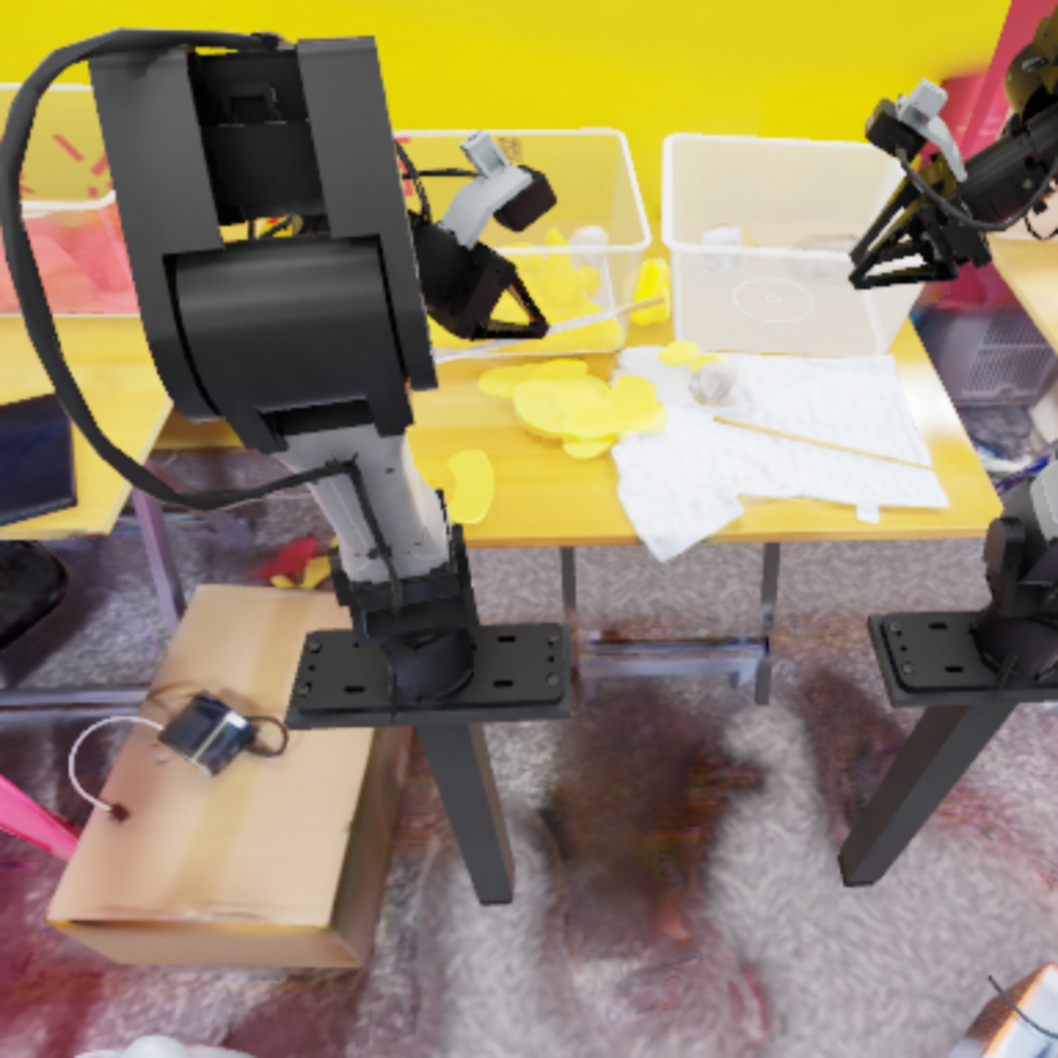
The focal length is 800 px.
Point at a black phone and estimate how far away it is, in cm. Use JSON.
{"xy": [34, 461], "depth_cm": 70.2}
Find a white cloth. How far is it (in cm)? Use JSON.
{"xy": [703, 464], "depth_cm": 80.5}
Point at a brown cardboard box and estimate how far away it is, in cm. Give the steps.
Location: (276, 877)
Edges: (225, 966), (229, 760)
Size in the image = √((229 − 225)² + (966 − 760)²) = 206 px
True size ≈ 23.6 cm
Depth = focal length × true size / size in the image = 800 × 23.6 / 206 = 91.7 cm
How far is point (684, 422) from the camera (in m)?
0.849
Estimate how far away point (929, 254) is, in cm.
63.4
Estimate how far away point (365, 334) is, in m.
0.280
